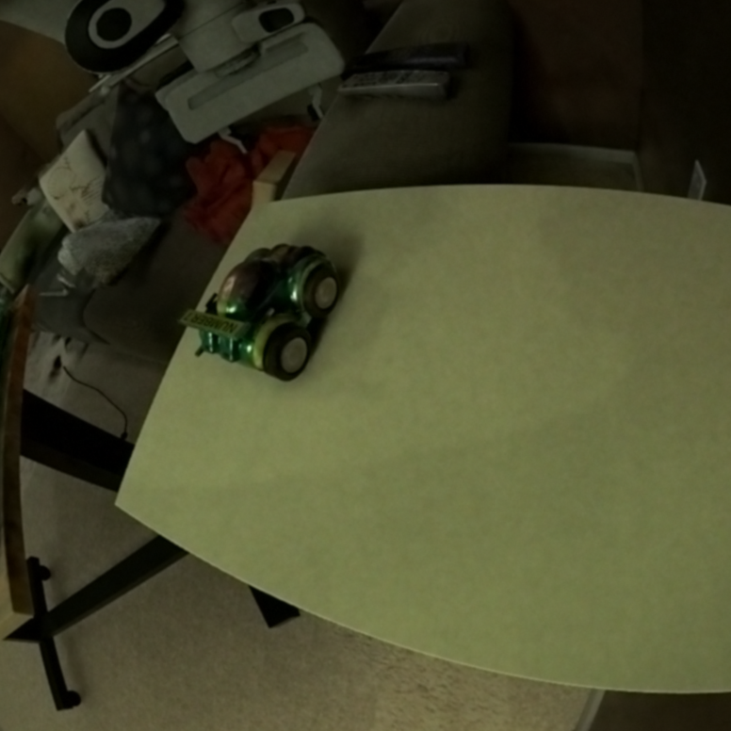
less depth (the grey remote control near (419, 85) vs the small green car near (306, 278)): the small green car
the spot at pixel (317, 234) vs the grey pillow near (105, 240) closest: the spot at pixel (317, 234)
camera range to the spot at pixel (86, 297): 121.0 cm
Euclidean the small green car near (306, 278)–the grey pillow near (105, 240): 104.7 cm
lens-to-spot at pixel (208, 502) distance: 19.8 cm
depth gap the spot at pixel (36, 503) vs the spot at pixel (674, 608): 127.3 cm
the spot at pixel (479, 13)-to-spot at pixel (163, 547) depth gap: 34.0 cm
